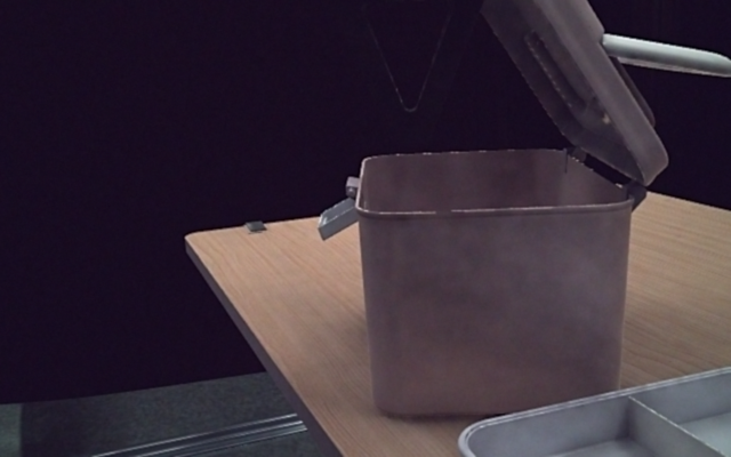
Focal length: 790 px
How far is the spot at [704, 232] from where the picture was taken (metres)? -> about 0.84 meters
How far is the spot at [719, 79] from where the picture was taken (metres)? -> about 2.04 meters
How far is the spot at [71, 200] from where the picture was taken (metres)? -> about 1.92 meters
